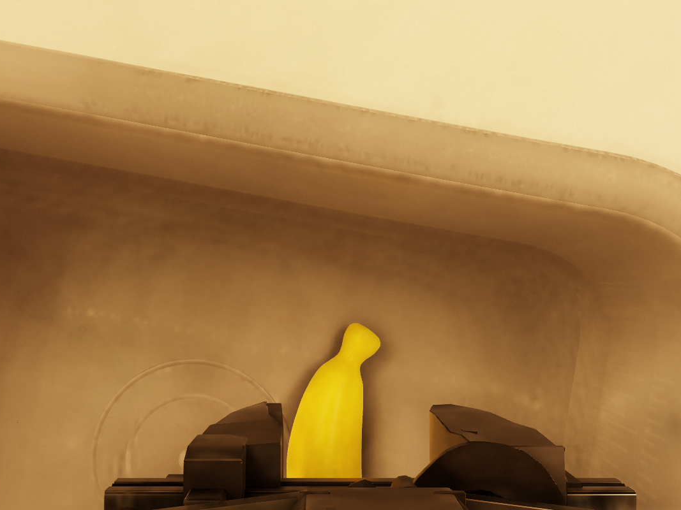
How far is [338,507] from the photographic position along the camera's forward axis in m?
0.107

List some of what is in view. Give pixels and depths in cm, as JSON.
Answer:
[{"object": "yellow banana", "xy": [323, 408], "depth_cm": 19.5}]

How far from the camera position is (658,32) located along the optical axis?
0.491ft

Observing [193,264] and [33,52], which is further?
[193,264]

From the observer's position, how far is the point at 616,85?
5.86 inches

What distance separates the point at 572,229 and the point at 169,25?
0.101 metres

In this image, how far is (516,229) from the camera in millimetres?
180

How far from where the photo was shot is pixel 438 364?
21.4 cm

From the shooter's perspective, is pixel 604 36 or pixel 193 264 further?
pixel 193 264

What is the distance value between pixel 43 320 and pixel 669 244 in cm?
17.1

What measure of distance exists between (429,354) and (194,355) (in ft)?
0.233

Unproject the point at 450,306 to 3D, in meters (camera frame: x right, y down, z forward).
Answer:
(0.033, 0.016, 0.215)

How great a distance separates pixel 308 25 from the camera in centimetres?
14.7

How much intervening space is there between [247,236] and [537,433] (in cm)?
10.6

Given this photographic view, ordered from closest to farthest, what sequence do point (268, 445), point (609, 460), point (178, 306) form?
point (268, 445) → point (609, 460) → point (178, 306)

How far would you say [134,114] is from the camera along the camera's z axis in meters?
0.140

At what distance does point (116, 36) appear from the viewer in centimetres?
14.5

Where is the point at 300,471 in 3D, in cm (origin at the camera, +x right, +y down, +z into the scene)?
(-1.1, 6.0, 19.3)
